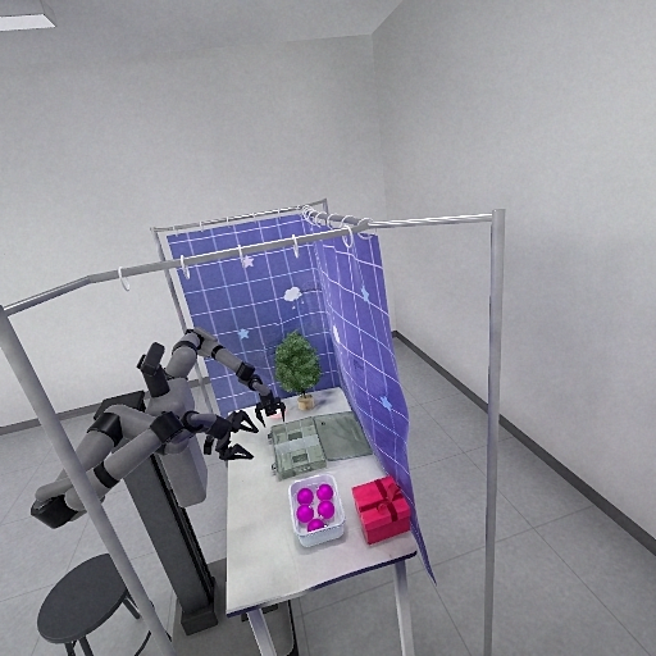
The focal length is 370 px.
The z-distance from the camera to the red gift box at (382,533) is 112 centimetres.
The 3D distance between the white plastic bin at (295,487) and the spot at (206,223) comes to 109 centimetres.
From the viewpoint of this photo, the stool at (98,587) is 143 centimetres away.
